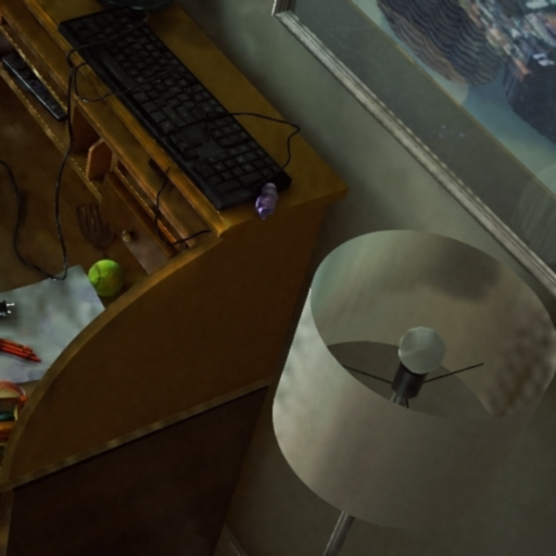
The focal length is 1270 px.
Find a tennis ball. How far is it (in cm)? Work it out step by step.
Location: (101, 273)
Endpoints: (98, 261), (115, 293)
Size in pixels = √((115 − 98)² + (293 − 261)²) = 36 px
Actual size ≈ 6.1 cm
Depth = focal length × actual size ÷ size in pixels = 1270 × 6.1 ÷ 36 = 215.2 cm
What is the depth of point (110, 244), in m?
2.311
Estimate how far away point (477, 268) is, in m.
1.705
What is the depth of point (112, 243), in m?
2.314
